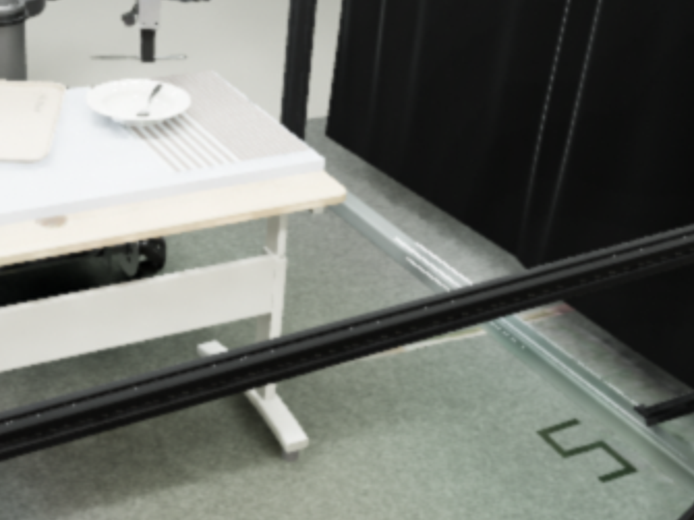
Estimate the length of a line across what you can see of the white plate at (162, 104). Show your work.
Actual size ≈ 20.5 cm
Edge pixels: (87, 102), (190, 102)
Size in pixels = 190 - 87 = 103 px
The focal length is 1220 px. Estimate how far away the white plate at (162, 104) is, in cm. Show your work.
Depth = focal length × actual size / size in pixels = 1220 × 20.5 / 103 = 242.8 cm
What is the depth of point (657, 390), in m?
2.893
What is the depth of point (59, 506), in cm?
245.4
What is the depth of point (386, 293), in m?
3.224
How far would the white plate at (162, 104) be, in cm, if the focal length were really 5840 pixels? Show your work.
Depth = focal length × actual size / size in pixels = 5840 × 20.5 / 103 = 1162.3 cm
